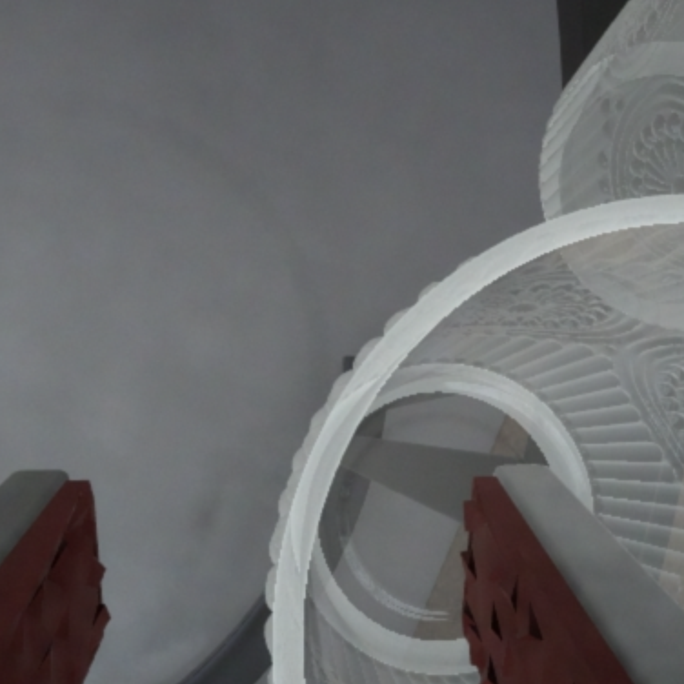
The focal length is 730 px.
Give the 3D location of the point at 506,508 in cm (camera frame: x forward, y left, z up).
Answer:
(6.1, -1.4, -1.4)

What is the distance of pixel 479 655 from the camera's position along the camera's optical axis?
0.063 m

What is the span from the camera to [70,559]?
0.059m

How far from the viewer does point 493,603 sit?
59mm

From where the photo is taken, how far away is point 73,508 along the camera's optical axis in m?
0.061

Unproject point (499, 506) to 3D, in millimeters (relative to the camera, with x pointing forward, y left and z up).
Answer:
(61, -13, -14)

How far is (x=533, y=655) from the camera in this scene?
1.94 inches

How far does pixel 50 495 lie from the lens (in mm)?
62

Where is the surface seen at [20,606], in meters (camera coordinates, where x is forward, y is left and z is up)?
(0.047, 0.022, -0.018)

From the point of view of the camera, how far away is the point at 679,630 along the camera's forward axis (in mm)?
43

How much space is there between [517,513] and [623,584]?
1.2 cm

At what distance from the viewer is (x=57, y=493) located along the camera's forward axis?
6.2cm

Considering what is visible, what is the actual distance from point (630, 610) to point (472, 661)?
0.076 feet

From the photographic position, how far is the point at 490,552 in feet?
0.197
